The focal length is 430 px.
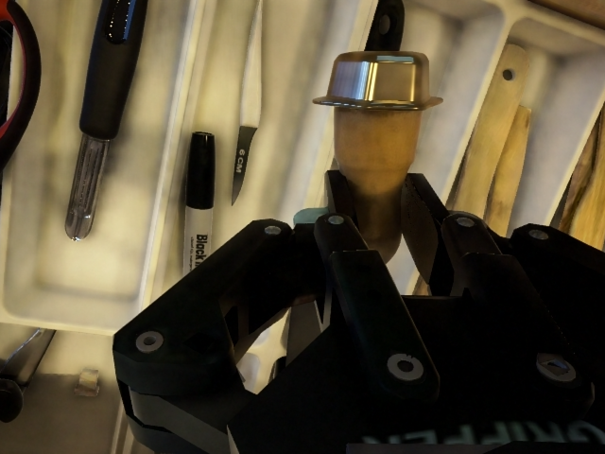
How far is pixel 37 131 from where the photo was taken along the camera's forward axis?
0.267 meters

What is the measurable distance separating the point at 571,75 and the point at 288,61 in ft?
0.715

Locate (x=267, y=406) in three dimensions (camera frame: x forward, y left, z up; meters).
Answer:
(0.075, 0.006, -0.031)

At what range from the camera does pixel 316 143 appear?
0.950 ft

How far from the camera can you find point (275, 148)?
32.2 cm

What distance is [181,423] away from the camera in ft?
0.267

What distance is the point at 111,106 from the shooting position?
0.273 meters

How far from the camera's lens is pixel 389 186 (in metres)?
0.156

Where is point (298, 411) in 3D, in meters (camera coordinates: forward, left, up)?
(0.073, 0.001, -0.031)

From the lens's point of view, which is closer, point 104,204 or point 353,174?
point 353,174

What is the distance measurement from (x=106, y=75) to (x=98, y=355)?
21.8cm

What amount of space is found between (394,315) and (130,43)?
0.256 meters

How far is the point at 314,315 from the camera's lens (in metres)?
0.338

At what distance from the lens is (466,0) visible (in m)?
0.284

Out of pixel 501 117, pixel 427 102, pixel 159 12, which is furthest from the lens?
pixel 501 117

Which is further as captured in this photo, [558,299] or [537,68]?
[537,68]

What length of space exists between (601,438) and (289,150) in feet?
0.904
